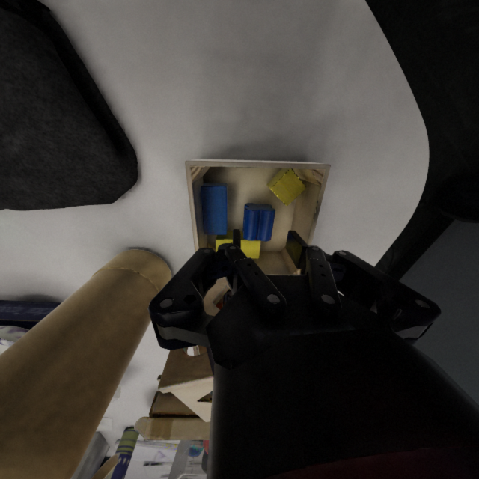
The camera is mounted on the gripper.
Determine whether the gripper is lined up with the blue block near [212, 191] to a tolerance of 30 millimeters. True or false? false
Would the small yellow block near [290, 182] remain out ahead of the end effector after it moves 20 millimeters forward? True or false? true
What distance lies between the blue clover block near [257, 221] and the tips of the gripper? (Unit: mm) The blue clover block near [257, 221] is 32 millimeters away.
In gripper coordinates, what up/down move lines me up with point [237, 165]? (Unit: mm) In the gripper's own frame, the vertical correction needed to align with point [237, 165] is 68 millimeters up.
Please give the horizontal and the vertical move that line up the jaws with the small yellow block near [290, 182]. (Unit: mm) 33 millimeters right and 49 millimeters up.
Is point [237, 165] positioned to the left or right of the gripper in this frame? From what I can see, left.
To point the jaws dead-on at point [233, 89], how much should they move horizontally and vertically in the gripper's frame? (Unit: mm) Needs 29 millimeters left and 137 millimeters up to point at point [233, 89].
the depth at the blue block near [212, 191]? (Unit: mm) I'd estimate 186 millimeters.
